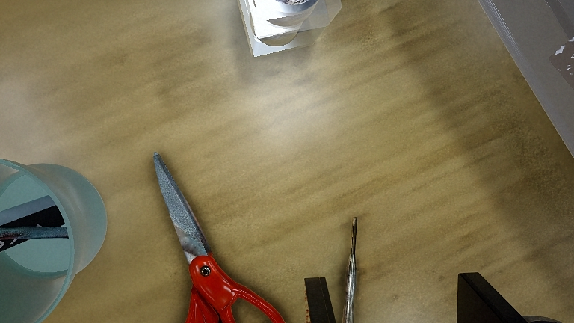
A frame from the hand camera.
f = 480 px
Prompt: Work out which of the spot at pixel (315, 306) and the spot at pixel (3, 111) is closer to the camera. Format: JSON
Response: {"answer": "spot at pixel (315, 306)"}

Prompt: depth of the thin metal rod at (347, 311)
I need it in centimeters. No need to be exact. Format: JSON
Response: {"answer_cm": 28}

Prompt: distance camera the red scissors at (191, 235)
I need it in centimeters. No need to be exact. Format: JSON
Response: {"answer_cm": 27}

